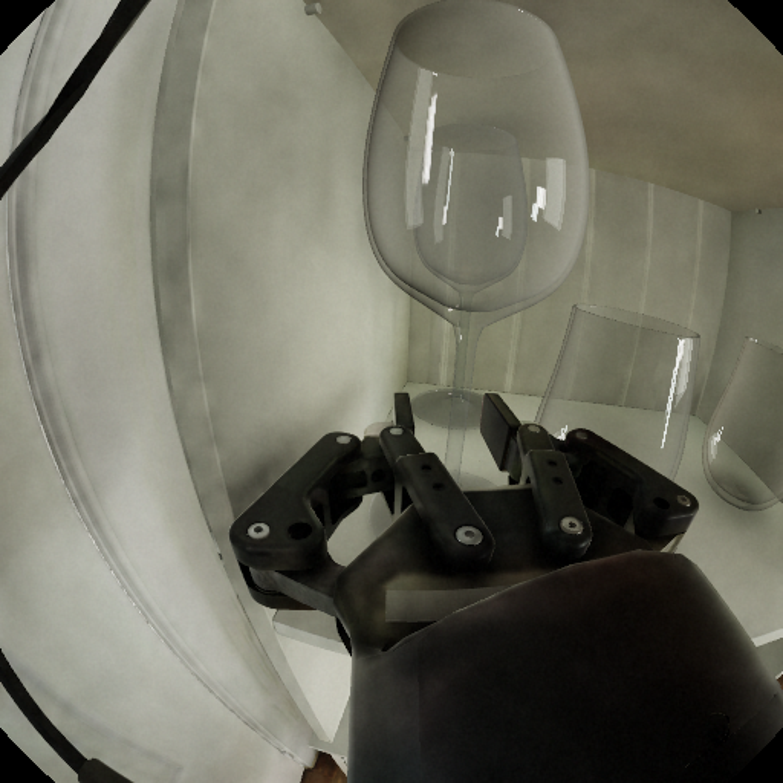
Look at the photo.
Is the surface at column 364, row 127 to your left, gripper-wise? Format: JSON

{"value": true}

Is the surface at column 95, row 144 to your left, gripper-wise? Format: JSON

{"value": true}

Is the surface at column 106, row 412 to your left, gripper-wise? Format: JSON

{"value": true}

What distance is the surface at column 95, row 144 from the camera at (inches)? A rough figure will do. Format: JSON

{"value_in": 5}

